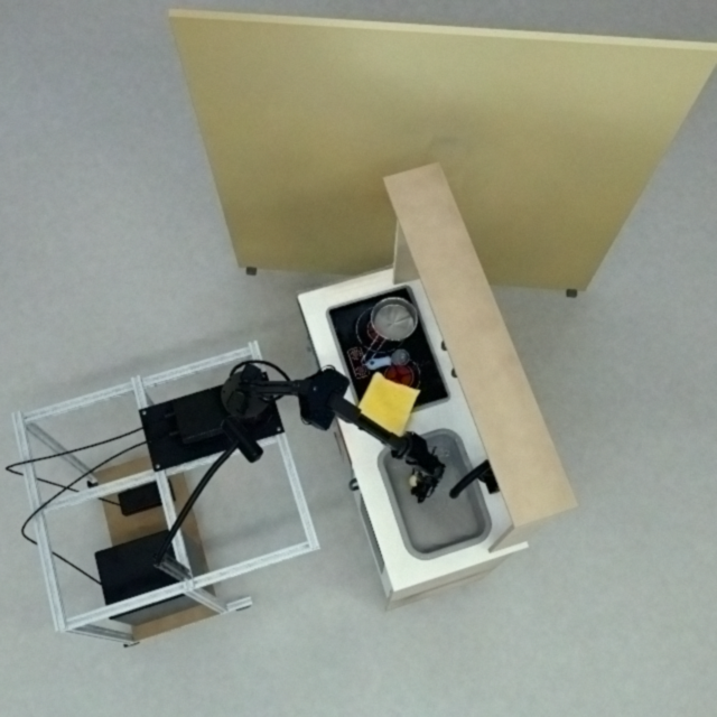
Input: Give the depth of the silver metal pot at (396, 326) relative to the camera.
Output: 1.97 m
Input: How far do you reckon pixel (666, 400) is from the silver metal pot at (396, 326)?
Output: 1.06 m
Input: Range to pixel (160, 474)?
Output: 1.88 m
